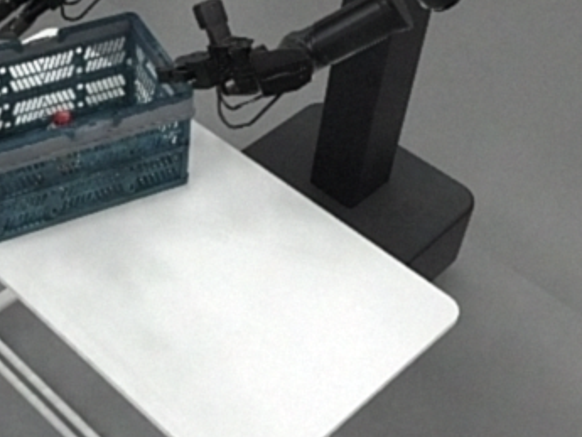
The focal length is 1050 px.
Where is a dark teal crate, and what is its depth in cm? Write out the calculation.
Position in the image: (36, 189)
Edge pixels: (50, 37), (94, 212)
Apparent span = √((94 − 50)² + (212 − 37)²) = 180 px
True span ≈ 37.6 cm
Distance = focal length × true span / apparent span = 1050 × 37.6 / 180 = 219.3 cm
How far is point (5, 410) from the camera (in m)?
2.70
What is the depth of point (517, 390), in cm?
277.2
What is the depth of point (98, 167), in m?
2.08
